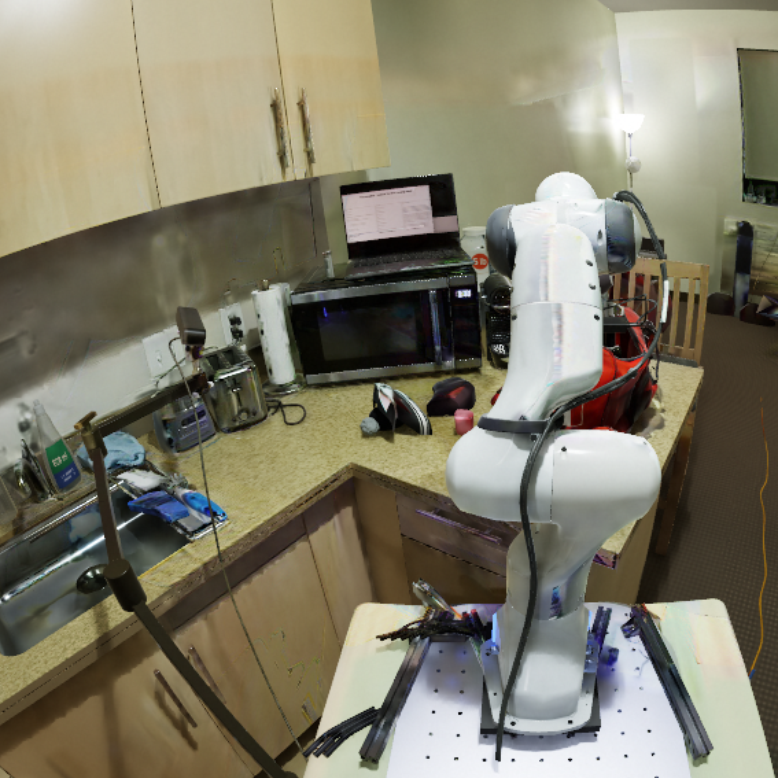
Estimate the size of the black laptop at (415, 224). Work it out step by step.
Physical span ≈ 35.5 cm
Endpoints: (345, 233), (457, 219)
Span in the image = √((457 - 345)² + (233 - 219)²) = 113 px
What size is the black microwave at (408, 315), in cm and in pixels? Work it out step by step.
Physical span ≈ 50.7 cm
Endpoints: (295, 327), (478, 309)
Span in the image = √((478 - 295)² + (327 - 309)²) = 184 px
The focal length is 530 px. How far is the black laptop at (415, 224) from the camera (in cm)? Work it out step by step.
Distance from the camera = focal length × physical span / span in the image = 530 × 35.5 / 113 = 166.5 cm
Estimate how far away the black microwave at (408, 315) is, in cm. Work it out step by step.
Distance from the camera = focal length × physical span / span in the image = 530 × 50.7 / 184 = 146.0 cm
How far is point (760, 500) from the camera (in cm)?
203.1
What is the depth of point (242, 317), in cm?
161.5
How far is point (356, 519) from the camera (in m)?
1.284
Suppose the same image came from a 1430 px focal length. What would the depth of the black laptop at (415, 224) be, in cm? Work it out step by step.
Distance from the camera = focal length × physical span / span in the image = 1430 × 35.5 / 113 = 449.2 cm
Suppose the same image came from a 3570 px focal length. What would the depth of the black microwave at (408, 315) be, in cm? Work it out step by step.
Distance from the camera = focal length × physical span / span in the image = 3570 × 50.7 / 184 = 983.7 cm
